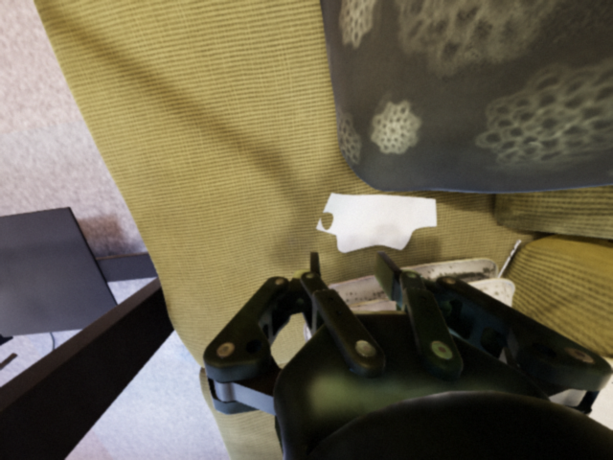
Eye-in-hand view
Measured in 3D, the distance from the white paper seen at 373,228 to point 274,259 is 0.170 meters.
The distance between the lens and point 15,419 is 0.198 meters.
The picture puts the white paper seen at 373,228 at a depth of 0.316 meters.
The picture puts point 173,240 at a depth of 0.313 meters.
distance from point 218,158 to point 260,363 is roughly 0.282 meters
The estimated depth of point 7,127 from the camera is 0.655 meters.
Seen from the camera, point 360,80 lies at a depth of 0.201 meters.
